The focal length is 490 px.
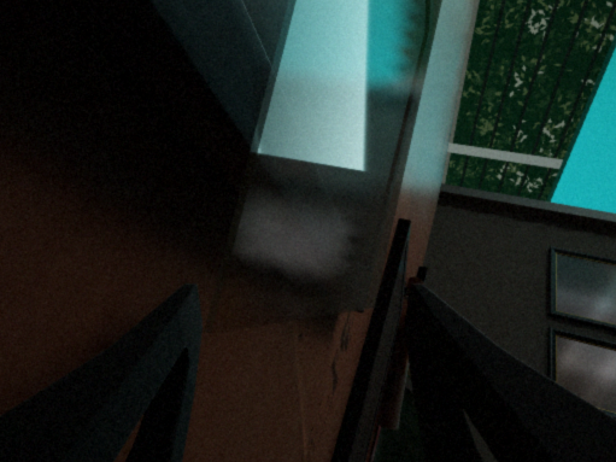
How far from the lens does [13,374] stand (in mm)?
79

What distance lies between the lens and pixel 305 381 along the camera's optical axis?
0.300 m

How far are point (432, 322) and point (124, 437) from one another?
0.058m

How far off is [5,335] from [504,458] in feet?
0.249

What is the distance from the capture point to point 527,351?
183.8 cm

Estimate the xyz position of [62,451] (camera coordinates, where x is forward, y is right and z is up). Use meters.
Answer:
(0.056, -0.028, -0.025)

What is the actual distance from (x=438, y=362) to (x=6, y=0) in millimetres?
91

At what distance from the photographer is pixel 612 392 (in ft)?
5.620

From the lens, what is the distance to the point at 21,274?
76mm

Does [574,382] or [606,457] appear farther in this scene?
[574,382]

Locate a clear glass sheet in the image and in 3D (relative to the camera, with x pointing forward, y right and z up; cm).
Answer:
(329, 141), at (16.4, 0.7, 3.0)

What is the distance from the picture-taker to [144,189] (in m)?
0.102

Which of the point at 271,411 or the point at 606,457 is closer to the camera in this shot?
the point at 606,457

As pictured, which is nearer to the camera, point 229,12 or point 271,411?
point 229,12

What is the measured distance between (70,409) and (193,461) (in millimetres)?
108

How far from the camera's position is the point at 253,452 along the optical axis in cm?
22.4

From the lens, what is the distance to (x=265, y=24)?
4.29 inches

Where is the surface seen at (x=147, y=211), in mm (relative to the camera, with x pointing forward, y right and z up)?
(105, -35, 4)
